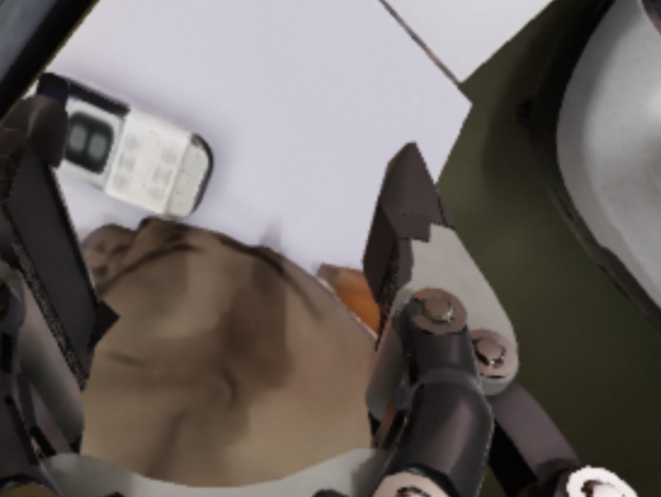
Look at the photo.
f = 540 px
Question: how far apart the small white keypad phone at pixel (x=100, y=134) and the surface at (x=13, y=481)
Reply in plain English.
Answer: The real-world distance between the small white keypad phone at pixel (x=100, y=134) and the surface at (x=13, y=481) is approximately 22.6 centimetres.

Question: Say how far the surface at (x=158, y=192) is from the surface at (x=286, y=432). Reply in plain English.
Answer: Measured in 3D, the distance from the surface at (x=158, y=192) to the surface at (x=286, y=432) is 15.1 centimetres.

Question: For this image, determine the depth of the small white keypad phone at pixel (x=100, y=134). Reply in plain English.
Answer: The small white keypad phone at pixel (x=100, y=134) has a depth from the camera of 25.0 centimetres.

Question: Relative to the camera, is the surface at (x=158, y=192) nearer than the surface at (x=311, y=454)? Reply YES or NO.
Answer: YES.

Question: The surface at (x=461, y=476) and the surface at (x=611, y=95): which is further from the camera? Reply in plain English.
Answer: Of the pair the surface at (x=461, y=476) and the surface at (x=611, y=95), the one farther out is the surface at (x=611, y=95).

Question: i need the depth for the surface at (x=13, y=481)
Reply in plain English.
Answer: The camera is separated from the surface at (x=13, y=481) by 5.4 centimetres.

